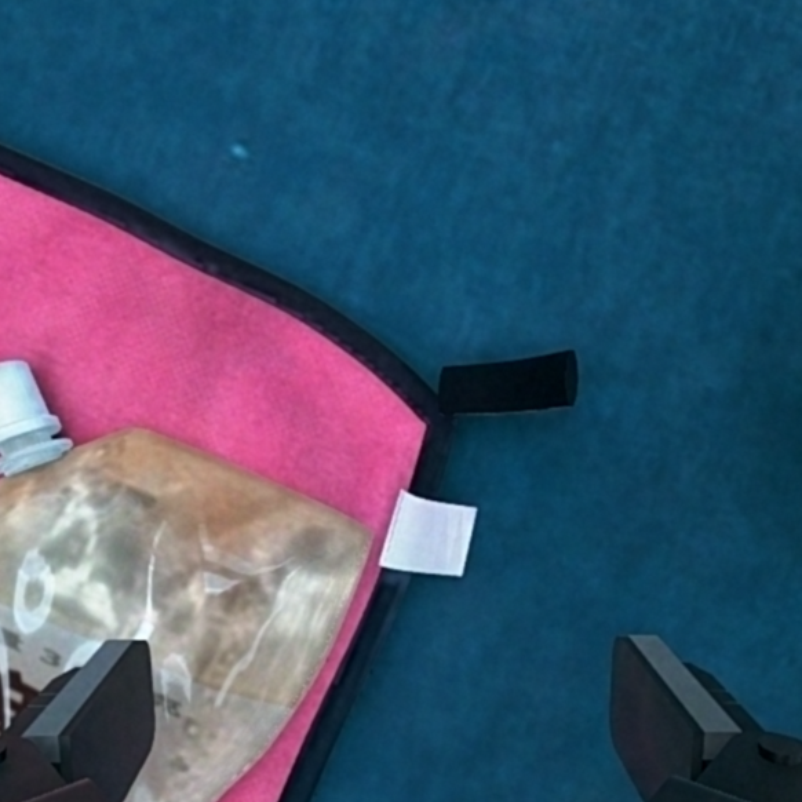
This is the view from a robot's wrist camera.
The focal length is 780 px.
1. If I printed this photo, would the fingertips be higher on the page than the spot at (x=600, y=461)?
no
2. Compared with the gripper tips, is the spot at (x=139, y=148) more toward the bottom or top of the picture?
top
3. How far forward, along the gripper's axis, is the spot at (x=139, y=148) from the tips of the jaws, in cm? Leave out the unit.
8.2
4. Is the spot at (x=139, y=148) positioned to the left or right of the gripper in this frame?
left
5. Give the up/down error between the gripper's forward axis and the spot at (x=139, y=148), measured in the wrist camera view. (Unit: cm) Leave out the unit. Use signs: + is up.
11.3
